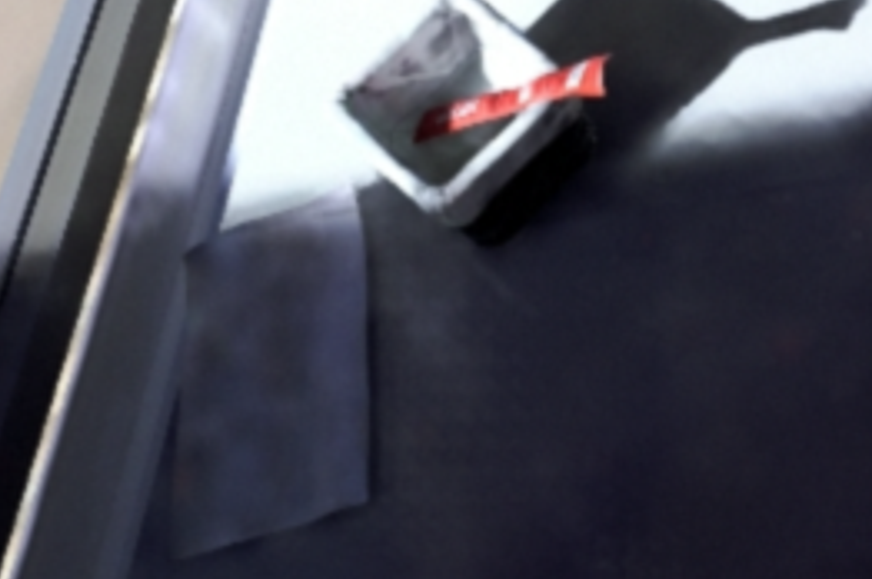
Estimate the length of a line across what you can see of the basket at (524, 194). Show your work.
True span ≈ 12.3 cm
Opposite edges: (474, 242), (592, 130)
Span in pixels = √((592 - 474)² + (242 - 130)²) = 163 px
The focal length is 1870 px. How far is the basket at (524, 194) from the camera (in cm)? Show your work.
Distance = focal length · true span / span in pixels = 1870 · 12.3 / 163 = 141.1 cm
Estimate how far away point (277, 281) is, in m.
1.517
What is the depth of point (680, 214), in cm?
135.2
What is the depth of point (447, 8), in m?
1.483
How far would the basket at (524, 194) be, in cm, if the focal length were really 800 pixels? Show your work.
Distance = focal length · true span / span in pixels = 800 · 12.3 / 163 = 60.4 cm
